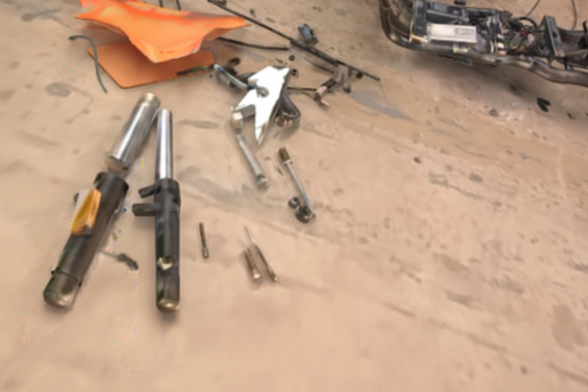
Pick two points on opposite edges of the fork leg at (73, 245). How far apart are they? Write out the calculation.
Real size ~ 20.6 cm
Edge pixels: (45, 302), (111, 173)
Size in pixels = sqrt((111 - 45)**2 + (302 - 173)**2) = 145 px
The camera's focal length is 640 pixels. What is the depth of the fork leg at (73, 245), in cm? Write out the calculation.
Depth = focal length * real size / size in pixels = 640 * 20.6 / 145 = 90.9 cm
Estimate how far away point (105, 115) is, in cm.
107.7
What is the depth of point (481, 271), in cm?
109.3
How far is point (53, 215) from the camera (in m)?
0.935
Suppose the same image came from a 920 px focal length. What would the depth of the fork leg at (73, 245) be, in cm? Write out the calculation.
Depth = focal length * real size / size in pixels = 920 * 20.6 / 145 = 130.7 cm
